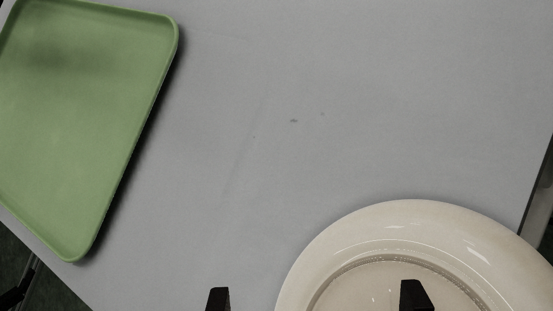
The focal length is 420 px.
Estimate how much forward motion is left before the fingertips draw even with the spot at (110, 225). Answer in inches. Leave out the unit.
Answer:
8.5
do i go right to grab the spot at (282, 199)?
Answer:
No.
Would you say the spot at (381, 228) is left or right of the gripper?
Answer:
right
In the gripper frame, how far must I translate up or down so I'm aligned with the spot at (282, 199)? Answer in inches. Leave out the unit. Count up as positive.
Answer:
-0.9
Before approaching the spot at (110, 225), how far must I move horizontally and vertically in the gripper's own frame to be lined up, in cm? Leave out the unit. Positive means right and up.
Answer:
(-17.4, -9.0)
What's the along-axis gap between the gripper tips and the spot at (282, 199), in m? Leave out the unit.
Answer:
0.141
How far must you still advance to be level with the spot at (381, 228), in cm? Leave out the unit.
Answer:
7.0
